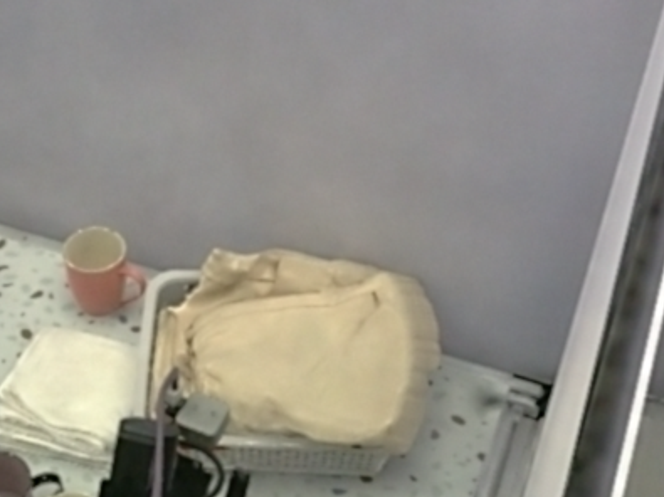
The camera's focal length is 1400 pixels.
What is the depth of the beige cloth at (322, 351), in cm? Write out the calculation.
Real span ~ 34.3 cm
Edge pixels: (158, 328), (436, 367)
Apparent span = sqrt((436 - 158)**2 + (367 - 328)**2) = 281 px
Depth = focal length * real span / apparent span = 1400 * 34.3 / 281 = 170.9 cm
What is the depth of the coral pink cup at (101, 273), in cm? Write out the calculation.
Real span ~ 11.7 cm
Edge pixels: (80, 230), (119, 308)
Apparent span = sqrt((119 - 80)**2 + (308 - 230)**2) = 87 px
Depth = focal length * real span / apparent span = 1400 * 11.7 / 87 = 188.3 cm
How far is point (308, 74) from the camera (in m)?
1.607
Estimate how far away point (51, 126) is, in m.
1.847
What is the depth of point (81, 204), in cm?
192.7
